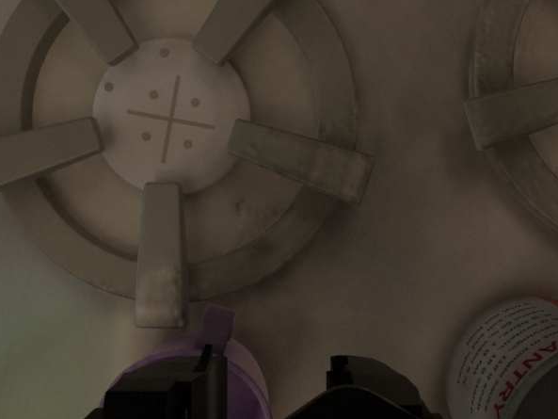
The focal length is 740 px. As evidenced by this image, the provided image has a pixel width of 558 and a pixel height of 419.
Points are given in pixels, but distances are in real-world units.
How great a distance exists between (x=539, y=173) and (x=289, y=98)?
91mm

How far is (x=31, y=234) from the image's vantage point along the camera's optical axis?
0.26 metres

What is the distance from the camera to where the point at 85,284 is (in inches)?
10.63

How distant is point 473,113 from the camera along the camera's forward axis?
0.24 m

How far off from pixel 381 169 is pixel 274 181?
0.126ft

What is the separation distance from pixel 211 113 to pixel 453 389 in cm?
12.4

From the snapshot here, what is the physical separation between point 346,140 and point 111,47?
8.3 cm

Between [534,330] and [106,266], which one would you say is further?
[106,266]

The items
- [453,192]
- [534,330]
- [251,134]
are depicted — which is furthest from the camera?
[453,192]

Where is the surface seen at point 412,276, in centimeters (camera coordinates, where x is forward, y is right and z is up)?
(26.5, 4.8, -2.4)

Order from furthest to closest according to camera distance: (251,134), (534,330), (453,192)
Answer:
1. (453,192)
2. (251,134)
3. (534,330)

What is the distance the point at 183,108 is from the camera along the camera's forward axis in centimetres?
25.5

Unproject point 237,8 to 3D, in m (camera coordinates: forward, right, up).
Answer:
(0.241, -0.013, 0.065)

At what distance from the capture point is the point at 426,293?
0.26 meters

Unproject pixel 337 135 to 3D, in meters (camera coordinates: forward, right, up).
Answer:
(0.255, 0.020, 0.025)

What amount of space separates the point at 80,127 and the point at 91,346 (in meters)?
0.08

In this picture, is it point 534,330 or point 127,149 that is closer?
point 534,330

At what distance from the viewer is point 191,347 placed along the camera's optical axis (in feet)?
0.73

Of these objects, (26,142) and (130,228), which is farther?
(130,228)

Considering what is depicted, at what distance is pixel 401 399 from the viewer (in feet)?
0.47

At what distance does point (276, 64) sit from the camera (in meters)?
0.26

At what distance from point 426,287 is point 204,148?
93 millimetres

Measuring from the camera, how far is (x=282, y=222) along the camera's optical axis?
0.841 ft
